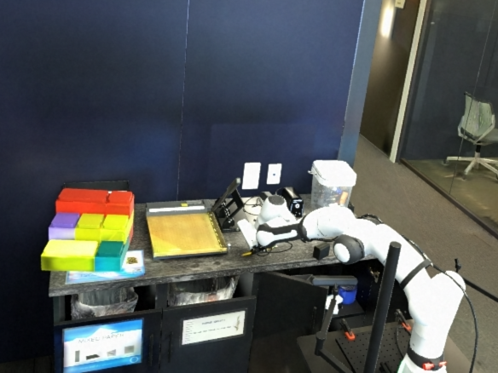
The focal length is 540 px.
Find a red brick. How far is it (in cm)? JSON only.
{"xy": [116, 206], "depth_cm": 221.8}
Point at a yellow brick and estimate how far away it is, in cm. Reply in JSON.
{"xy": [80, 258], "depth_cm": 206.2}
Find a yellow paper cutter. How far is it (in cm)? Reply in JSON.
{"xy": [194, 229], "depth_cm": 238.8}
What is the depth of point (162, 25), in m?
2.385
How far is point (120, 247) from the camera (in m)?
2.128
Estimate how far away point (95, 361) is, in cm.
216.1
